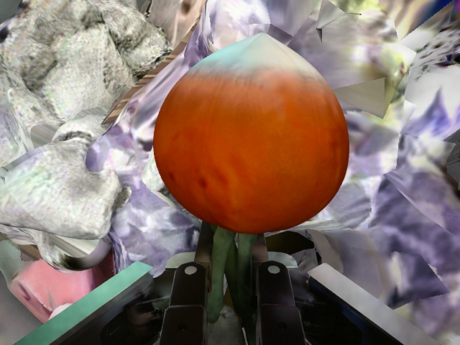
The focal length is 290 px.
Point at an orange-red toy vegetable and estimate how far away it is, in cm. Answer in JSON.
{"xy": [215, 155], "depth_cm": 9.8}
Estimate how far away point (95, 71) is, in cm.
16.9
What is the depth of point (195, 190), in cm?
10.7
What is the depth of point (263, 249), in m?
0.127
